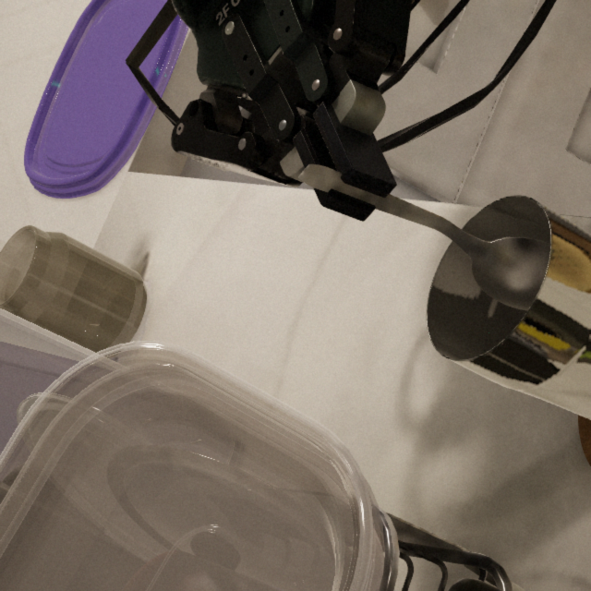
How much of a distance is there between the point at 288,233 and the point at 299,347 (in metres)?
0.09

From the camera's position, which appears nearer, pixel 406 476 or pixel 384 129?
pixel 406 476

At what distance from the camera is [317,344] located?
3.447 ft

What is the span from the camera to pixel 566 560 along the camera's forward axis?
2.721ft

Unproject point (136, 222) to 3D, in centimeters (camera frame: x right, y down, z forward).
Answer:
(-10.0, -4.6, 128.3)

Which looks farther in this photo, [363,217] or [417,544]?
[417,544]

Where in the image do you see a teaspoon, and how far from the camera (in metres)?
(498,268), 0.760 metres

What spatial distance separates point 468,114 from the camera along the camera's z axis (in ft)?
4.80

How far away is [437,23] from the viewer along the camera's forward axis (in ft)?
4.76

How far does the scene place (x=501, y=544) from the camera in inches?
34.10

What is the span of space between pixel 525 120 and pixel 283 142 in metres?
0.75

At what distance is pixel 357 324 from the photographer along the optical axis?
1028 mm

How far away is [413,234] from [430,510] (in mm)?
165

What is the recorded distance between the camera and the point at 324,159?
2.416 ft

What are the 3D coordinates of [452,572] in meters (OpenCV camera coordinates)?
(0.068, 0.120, 0.886)

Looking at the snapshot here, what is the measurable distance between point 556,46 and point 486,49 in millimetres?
62

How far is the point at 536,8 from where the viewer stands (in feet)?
4.86
